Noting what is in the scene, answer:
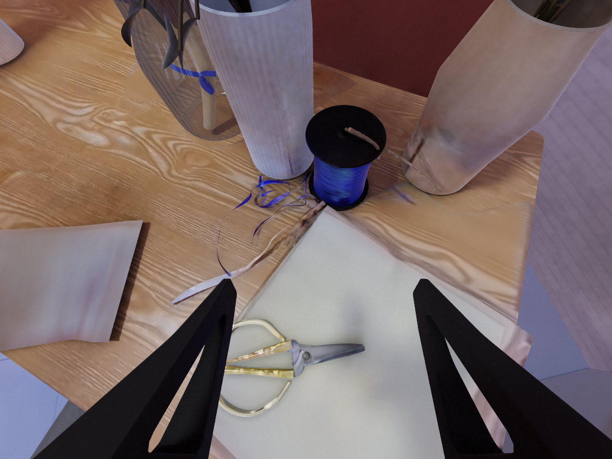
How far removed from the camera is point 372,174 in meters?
0.35

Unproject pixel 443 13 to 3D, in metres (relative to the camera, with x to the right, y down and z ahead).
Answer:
(0.524, -0.816, 0.851)

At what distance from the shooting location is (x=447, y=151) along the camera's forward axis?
0.25 m

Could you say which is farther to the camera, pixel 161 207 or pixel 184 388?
pixel 161 207

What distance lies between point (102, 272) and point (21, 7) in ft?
2.31

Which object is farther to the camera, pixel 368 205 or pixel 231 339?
pixel 368 205

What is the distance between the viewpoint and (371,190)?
1.107 ft

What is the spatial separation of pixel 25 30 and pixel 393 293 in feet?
2.88

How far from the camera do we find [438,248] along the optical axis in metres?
0.30

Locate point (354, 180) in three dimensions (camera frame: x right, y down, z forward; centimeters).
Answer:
(6.1, -5.9, 27.7)

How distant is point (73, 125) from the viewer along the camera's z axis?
0.41 meters

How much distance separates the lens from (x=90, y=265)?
1.020ft

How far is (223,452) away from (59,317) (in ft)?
0.81

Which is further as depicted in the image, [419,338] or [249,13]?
[419,338]

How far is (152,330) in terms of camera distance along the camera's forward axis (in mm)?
285

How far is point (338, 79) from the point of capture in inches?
16.79

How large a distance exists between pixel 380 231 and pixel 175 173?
1.036 feet
